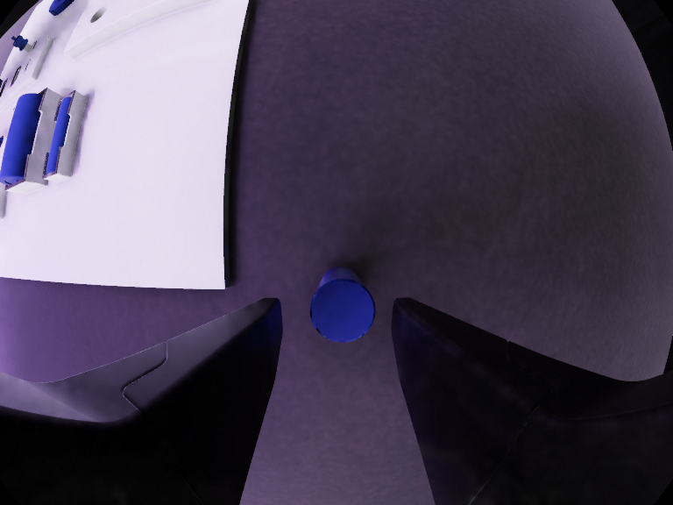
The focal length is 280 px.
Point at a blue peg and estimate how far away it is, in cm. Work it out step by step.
Position in the image: (342, 293)
Opposite edges: (315, 292), (373, 321)
Span in pixels = sqrt((373 - 315)^2 + (321 - 292)^2) = 65 px
Physical span ≈ 1.6 cm
Distance from the camera = focal length * physical span / span in pixels = 280 * 1.6 / 65 = 6.9 cm
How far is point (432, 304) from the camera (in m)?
0.116
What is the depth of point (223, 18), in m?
0.107
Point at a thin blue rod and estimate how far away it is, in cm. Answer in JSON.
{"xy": [60, 121], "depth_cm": 9.4}
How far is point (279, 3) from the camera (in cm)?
11.4
